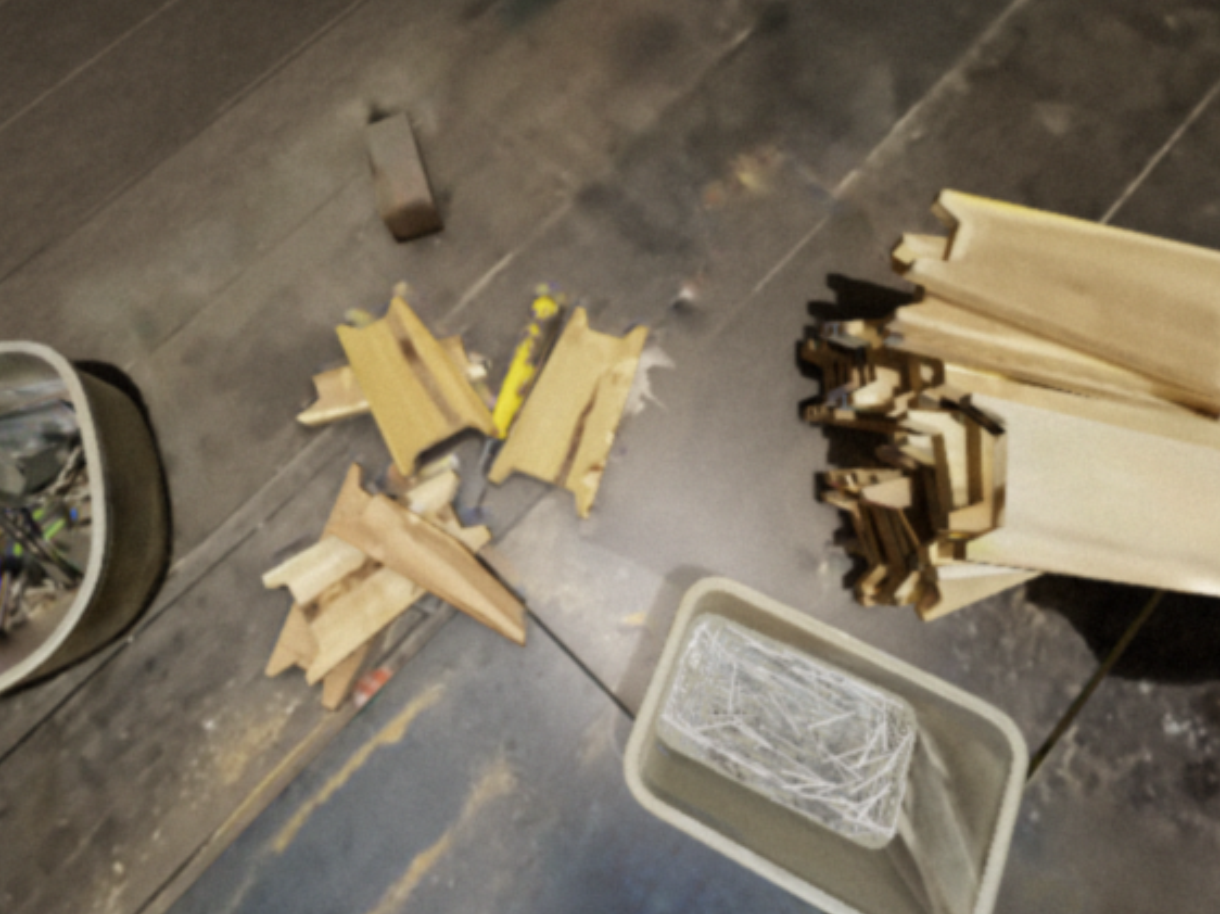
**What is the width of the plastic nail tub at (917, 893)?
A: 2.8 inches B: 5.0 inches**
B

**How much is the distance from the pale wooden side panel at (1119, 489) to the plastic nail tub at (917, 893)?
A: 19.3 inches B: 9.3 inches C: 40.2 inches D: 4.5 inches**
B

**How far does the camera sit from the pale wooden side panel at (1119, 489)?
A: 9.8 inches B: 5.7 inches**
A

**Checking: how far is the plastic nail tub at (917, 893) from my camera right now?
A: 23.6 inches B: 11.4 inches**
B

